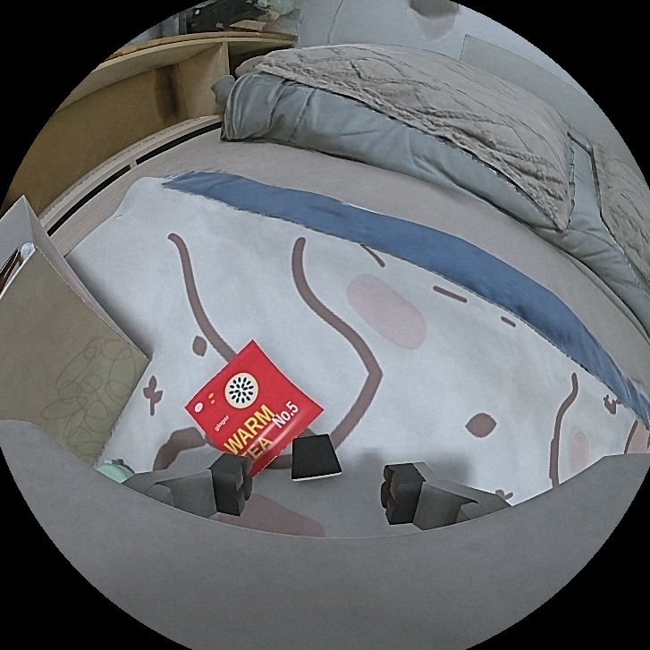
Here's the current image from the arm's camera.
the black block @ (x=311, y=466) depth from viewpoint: 0.107 m
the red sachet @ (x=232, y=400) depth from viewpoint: 0.138 m
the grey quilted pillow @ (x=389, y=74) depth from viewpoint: 0.264 m
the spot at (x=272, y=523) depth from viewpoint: 0.105 m
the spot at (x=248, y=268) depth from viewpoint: 0.197 m
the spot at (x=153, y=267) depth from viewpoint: 0.194 m
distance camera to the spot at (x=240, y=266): 0.198 m
